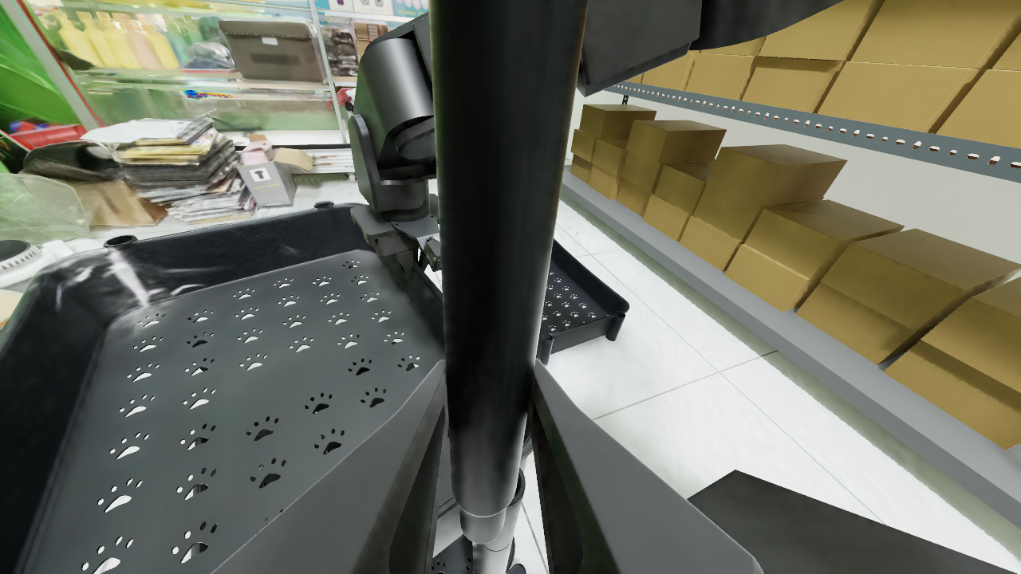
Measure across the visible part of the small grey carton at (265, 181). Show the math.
Physical span ≈ 29.2 cm
Opposite edges: (256, 204), (281, 147)
Span in pixels = sqrt((281 - 256)^2 + (204 - 147)^2) = 62 px
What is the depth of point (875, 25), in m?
0.65
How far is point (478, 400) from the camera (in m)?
0.09
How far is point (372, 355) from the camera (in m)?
0.38
